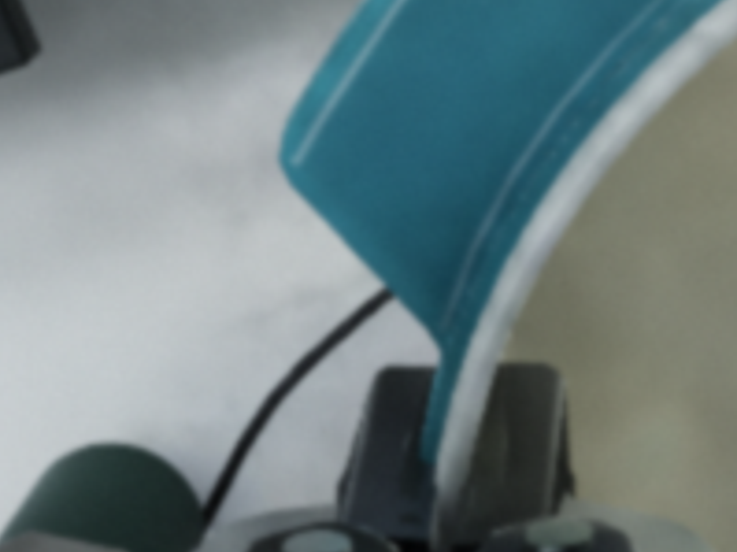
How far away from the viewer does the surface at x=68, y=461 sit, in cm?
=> 111.4
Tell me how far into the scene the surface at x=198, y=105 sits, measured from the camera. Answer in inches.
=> 42.3
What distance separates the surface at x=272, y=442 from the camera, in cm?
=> 112.6
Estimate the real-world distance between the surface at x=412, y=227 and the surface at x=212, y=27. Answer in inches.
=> 35.4
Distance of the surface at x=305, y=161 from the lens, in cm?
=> 17.2
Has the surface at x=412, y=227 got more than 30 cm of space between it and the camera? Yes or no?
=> No.
